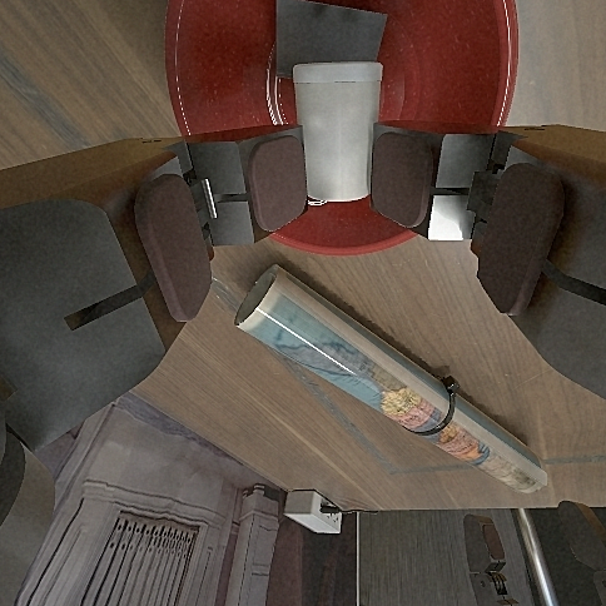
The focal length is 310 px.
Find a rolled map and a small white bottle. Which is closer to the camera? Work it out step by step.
Rolled map: at (374, 377), depth ≈ 28.4 cm
Small white bottle: at (331, 170), depth ≈ 12.5 cm
Comparison: 12.5 < 28.4
Closer: small white bottle
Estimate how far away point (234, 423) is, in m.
0.509
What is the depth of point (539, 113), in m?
0.185
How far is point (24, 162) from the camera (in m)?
0.243
